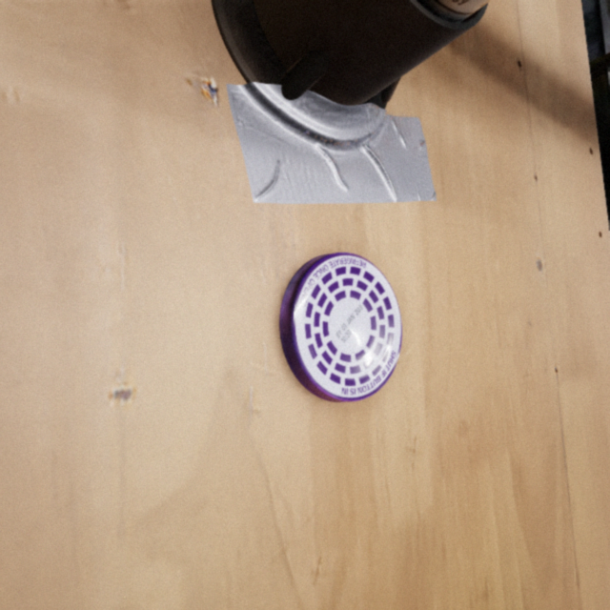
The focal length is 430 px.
* **depth at pixel <607, 335>:** 0.383 meters
* **pixel <21, 54> depth (from camera):** 0.132 meters
* **farther item, pixel <498, 609> vs pixel <115, 375>:** pixel <498, 609>
* **range to pixel <89, 489>:** 0.130 meters
* **pixel <495, 516>/pixel <124, 411> closer to camera:** pixel <124, 411>
